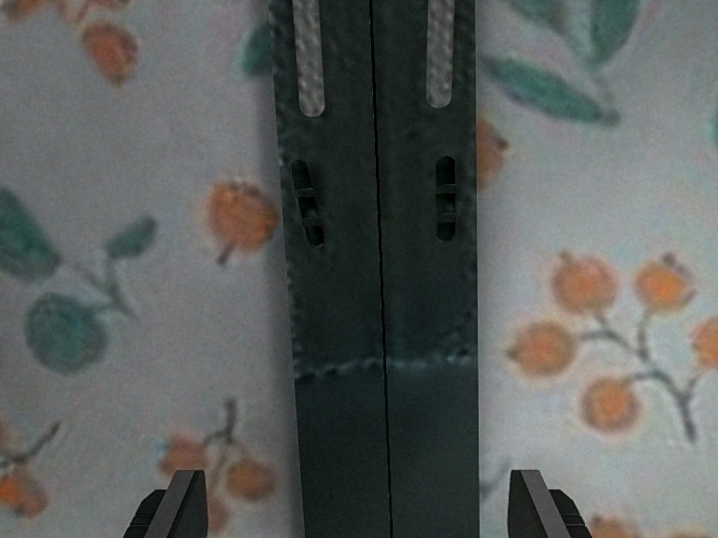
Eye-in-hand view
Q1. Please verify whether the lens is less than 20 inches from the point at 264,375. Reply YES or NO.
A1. YES

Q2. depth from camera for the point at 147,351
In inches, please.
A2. From the lens, the point at 147,351 is about 9.6 inches away.

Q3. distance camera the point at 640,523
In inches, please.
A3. The photo places the point at 640,523 at a depth of 9.7 inches.

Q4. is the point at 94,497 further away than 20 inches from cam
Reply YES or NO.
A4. NO

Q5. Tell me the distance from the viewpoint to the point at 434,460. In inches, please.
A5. From the lens, the point at 434,460 is about 9.0 inches away.

